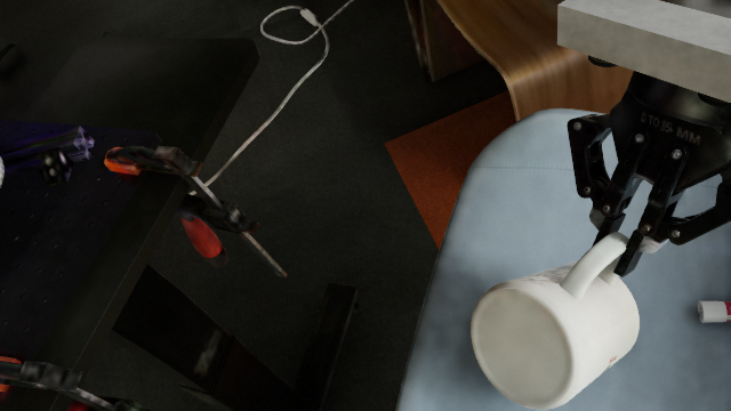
Please tell me the depth of the white mug seen at x=587, y=324 as seen from the camera.
=> 40.9 centimetres
So is the marker seen at x=719, y=309 further from the camera than 20 centimetres, would you say? Yes or no?
=> yes
depth check: the spot at x=243, y=126 beyond the spot at x=671, y=40? Yes or no?
=> yes
For the log: distance between the marker seen at x=719, y=309 and the white mug seen at x=587, y=324?
=> 15.8 centimetres
So how far away from us is the spot at x=612, y=180 in this picture?
=> 40.6 centimetres
Who's farther from the camera here, the spot at x=103, y=111 or the spot at x=685, y=330?
=> the spot at x=103, y=111
What's the straight distance from the spot at x=239, y=91 over to the spot at x=671, y=40?
=> 44.6 centimetres
